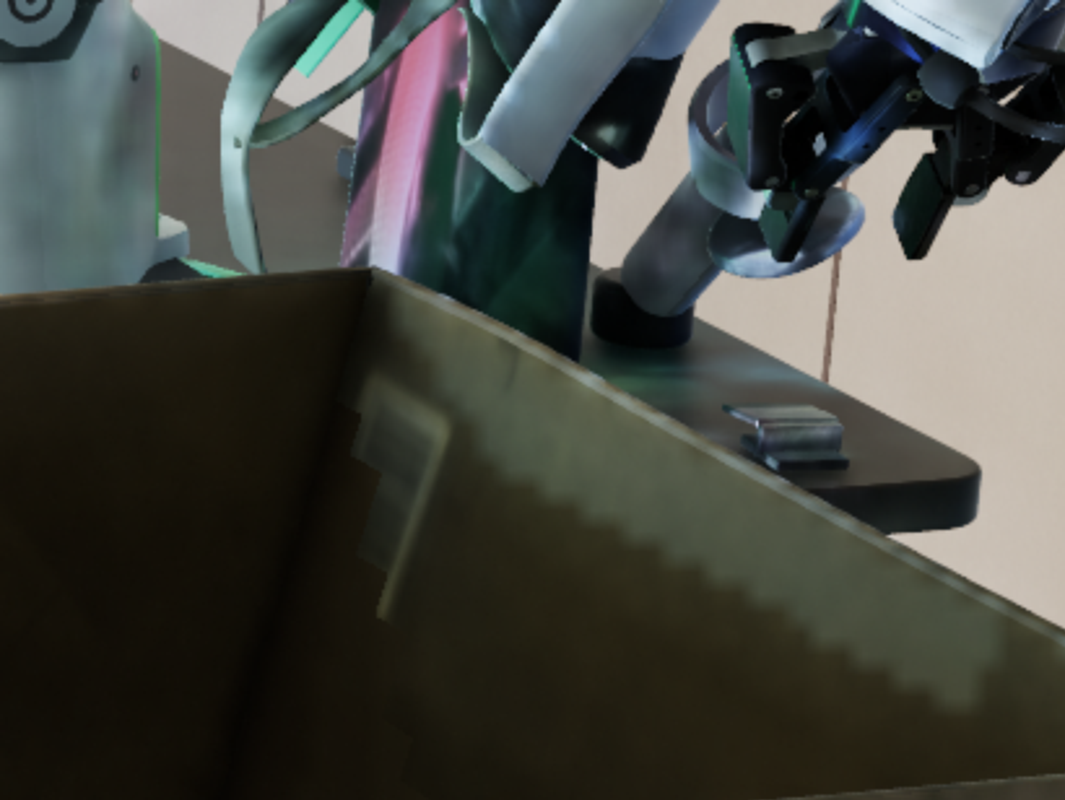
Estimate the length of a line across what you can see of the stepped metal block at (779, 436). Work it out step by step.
Real span ~ 3.6 cm
Edges: (740, 436), (840, 436)
Span in the image = 840 - 740 = 100 px
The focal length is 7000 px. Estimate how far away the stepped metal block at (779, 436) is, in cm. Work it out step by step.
Distance from the camera = focal length * real span / span in the image = 7000 * 3.6 / 100 = 252.0 cm
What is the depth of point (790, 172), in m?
2.368
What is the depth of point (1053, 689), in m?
1.760
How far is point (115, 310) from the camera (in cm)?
200.1
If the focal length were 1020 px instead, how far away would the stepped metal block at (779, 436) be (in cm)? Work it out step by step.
Distance from the camera = focal length * real span / span in the image = 1020 * 3.6 / 100 = 36.7 cm
